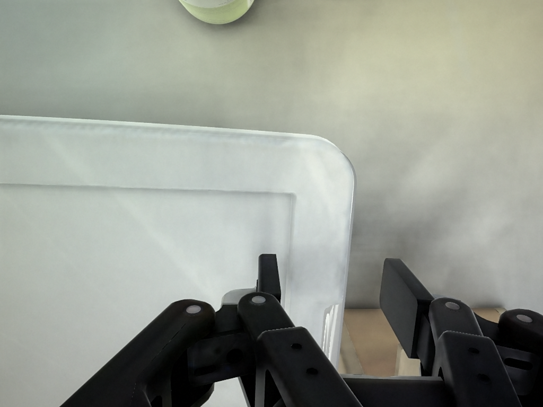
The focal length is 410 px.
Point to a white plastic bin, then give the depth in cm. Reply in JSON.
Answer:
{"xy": [335, 322], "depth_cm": 18.5}

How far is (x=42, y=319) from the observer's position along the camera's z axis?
182 millimetres

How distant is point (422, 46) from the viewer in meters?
0.265

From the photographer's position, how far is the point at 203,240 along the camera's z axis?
17.5 cm

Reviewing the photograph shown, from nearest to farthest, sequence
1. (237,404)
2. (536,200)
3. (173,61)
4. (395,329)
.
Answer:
(395,329), (237,404), (173,61), (536,200)

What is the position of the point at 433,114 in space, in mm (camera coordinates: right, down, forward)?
(110, -60, 277)

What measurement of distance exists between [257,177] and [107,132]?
0.197ft

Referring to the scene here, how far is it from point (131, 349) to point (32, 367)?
0.129m

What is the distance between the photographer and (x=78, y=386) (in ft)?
0.631

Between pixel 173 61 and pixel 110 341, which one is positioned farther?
pixel 173 61

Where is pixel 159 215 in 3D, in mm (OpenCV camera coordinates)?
(-47, 5, 172)

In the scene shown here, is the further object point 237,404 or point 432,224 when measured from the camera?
point 432,224

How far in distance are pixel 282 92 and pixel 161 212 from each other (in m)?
0.136

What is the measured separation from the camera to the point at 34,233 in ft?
0.563

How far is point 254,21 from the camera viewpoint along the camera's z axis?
0.845ft

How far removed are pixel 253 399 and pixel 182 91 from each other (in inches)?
8.14

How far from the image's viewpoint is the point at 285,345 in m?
0.092

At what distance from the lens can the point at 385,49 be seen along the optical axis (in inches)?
10.43
